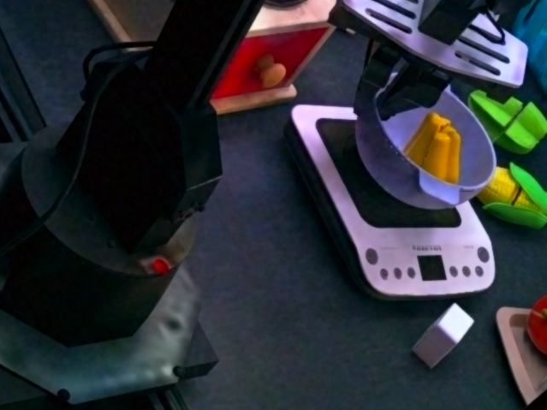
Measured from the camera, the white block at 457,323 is 118.0 cm away.
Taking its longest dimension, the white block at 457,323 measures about 5.0 cm.
